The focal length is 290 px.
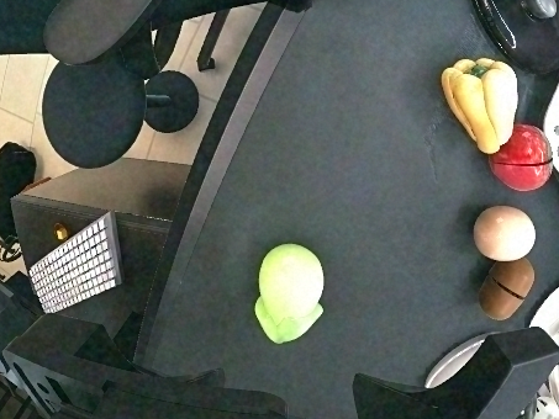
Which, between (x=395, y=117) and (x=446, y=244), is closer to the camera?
(x=395, y=117)

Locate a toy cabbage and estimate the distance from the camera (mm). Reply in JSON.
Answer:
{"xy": [291, 265], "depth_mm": 174}

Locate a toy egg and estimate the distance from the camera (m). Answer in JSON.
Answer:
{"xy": [512, 242], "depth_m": 0.156}

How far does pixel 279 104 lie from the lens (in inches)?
6.93

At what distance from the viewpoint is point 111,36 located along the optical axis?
23.2 centimetres

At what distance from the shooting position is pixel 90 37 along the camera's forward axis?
23.0 cm

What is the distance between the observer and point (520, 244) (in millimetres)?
155

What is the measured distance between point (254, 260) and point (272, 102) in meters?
0.116

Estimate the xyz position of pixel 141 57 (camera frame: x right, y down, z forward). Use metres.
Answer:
(-0.232, -0.268, 0.409)

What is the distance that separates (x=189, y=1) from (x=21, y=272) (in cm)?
176.4

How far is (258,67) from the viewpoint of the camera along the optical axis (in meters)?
0.169

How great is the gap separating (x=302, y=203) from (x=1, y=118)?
1.582m

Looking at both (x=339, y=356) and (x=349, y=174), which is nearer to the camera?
(x=349, y=174)

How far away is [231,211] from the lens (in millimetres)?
203

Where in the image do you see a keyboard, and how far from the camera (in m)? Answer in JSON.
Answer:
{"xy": [80, 254], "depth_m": 0.501}

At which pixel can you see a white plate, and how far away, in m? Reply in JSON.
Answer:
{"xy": [549, 313], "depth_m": 0.229}

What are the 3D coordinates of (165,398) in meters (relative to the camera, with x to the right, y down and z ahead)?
(-0.017, 0.029, 0.034)

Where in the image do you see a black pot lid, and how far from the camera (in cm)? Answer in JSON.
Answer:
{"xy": [530, 43], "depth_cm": 13.0}

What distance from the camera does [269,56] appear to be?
16.6 cm

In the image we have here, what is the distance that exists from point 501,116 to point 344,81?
99 millimetres

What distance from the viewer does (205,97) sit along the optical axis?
882 mm

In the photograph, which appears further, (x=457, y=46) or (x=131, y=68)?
(x=131, y=68)
